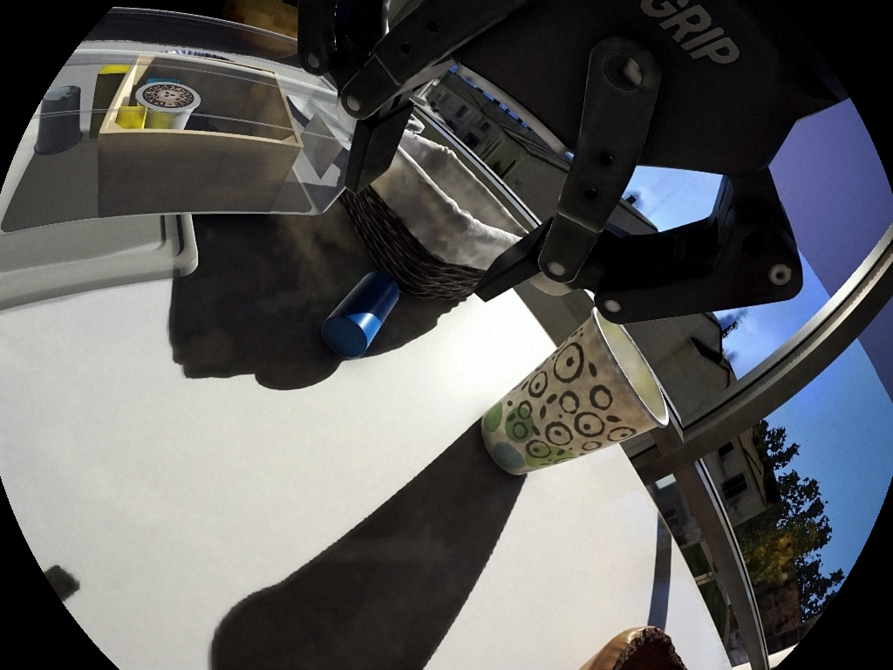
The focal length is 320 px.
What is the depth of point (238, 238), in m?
0.185
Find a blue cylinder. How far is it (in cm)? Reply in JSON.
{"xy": [346, 337], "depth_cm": 17.9}
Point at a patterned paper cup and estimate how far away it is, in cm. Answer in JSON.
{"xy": [554, 428], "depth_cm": 18.0}
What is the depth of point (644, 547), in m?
0.271
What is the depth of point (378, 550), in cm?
13.1
